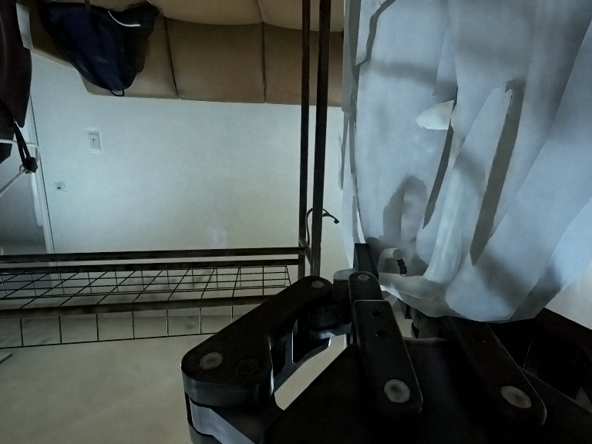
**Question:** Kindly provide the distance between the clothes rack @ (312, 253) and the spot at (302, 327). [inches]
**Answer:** Estimated: 17.3 inches.

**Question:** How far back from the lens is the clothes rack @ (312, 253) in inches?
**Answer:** Looks like 22.2 inches.

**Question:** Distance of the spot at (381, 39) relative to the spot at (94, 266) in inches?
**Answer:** I get 32.3 inches.

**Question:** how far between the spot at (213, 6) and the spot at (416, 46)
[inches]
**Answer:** I get 77.6 inches.

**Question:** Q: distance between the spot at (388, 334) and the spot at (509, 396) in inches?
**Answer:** That's roughly 1.1 inches.

